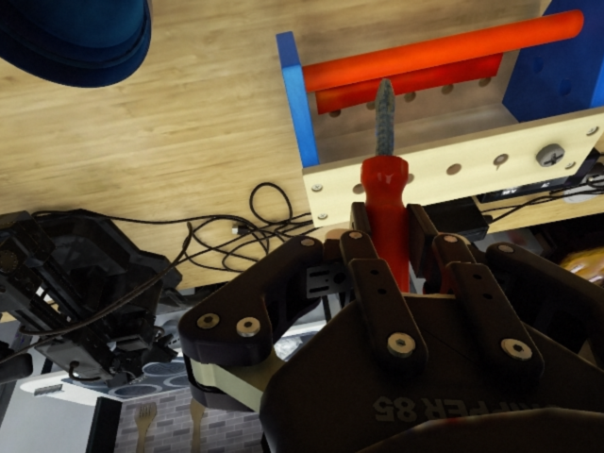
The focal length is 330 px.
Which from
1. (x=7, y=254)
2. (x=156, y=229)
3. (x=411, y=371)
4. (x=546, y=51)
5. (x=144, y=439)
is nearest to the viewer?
(x=411, y=371)

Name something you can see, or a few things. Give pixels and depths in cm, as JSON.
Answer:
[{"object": "grey toy bolt", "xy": [553, 153], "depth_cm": 25.3}, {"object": "dark blue cup", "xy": [76, 71], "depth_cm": 19.0}, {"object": "black cables", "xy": [597, 167], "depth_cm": 44.9}]

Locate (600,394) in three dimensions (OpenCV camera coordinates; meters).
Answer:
(0.063, 0.035, 0.065)

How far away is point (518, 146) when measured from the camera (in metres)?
0.255

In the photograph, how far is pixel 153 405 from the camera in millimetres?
899

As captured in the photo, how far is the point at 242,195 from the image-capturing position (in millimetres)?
435

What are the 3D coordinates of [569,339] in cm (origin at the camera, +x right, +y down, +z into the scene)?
(8.8, 3.7, 10.3)

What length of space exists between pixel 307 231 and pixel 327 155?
171 millimetres

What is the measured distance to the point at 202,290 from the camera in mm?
613

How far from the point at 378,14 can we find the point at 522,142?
0.163 m

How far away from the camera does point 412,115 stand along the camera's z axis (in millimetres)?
356

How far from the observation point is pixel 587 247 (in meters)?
0.960

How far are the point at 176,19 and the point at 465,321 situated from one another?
30.4 centimetres

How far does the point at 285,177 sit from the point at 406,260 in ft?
0.938

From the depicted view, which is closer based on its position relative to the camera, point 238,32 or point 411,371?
point 411,371

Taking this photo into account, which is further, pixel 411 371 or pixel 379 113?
pixel 379 113

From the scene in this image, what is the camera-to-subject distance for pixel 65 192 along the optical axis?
0.397 meters

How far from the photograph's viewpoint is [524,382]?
6.5cm
